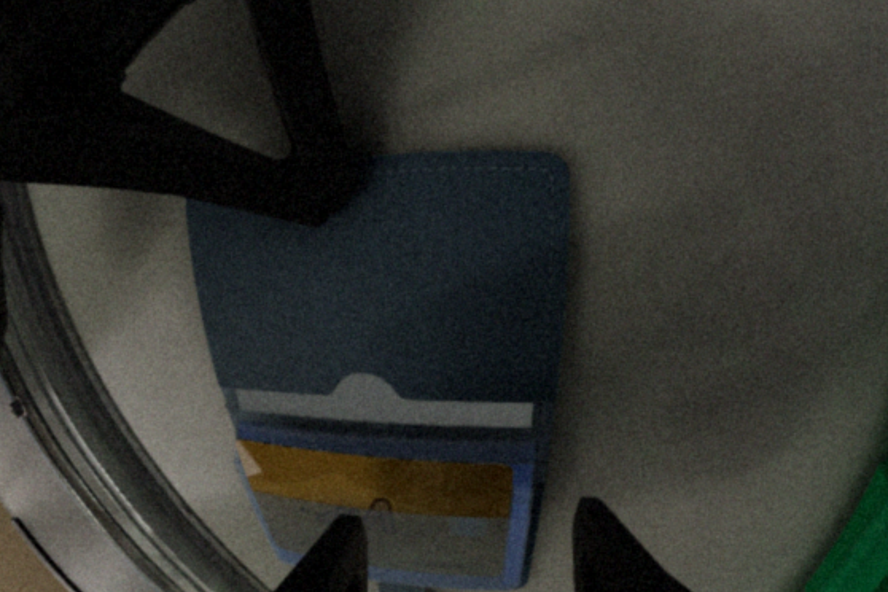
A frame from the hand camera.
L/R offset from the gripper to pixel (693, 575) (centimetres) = right by 11.0
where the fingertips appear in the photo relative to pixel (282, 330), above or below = below
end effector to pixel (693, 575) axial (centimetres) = 0.8
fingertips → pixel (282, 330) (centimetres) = 7.3
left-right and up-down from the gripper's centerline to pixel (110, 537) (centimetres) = left by 22.7 and down by 10.2
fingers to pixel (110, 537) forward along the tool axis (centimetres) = 2.9
